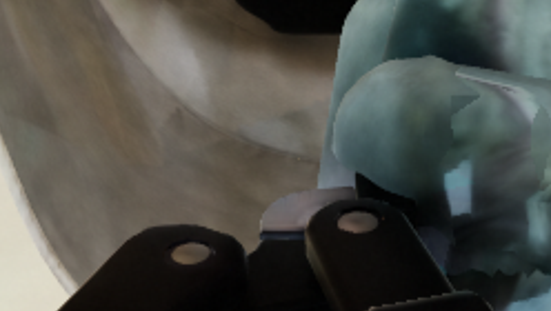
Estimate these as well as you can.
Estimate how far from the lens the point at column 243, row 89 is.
65.9 cm
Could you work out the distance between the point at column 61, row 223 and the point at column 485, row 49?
31.1 cm
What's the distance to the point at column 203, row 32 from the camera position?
69.2 cm
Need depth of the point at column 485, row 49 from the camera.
13.5 cm
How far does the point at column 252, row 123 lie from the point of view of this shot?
62.8 cm
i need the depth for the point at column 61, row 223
42.4 cm
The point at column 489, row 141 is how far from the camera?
12.8 cm
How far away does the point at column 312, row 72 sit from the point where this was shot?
71.7 cm
